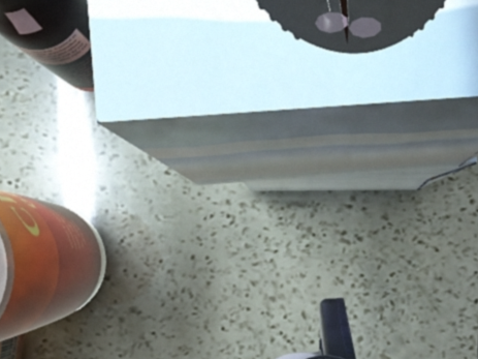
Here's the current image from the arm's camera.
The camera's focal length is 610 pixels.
Given the gripper's current pointing direction, how far ahead of the fingertips is pixel (251,230)?
Answer:
21.6 centimeters
Distance the end effector must still advance to draw even with pixel (255,265)?
Answer:
21.0 centimeters
Left or right: where is pixel (251,230) relative to the jaws?
Answer:
Left
distance left right from fingers to pixel (255,265)?
Answer:
Left 5.9 centimeters
